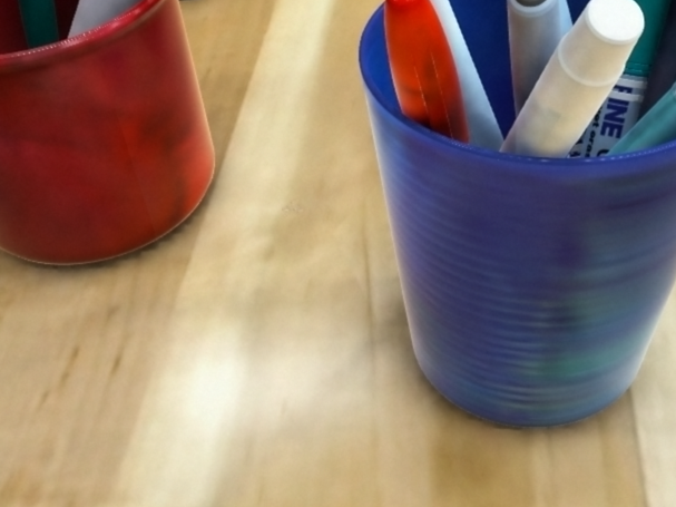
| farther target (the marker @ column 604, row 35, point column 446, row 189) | Point column 446, row 189 |
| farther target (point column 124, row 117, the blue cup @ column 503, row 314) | Point column 124, row 117 |
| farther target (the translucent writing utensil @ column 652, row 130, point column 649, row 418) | Point column 649, row 418 |
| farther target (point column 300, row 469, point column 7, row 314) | Point column 7, row 314 |
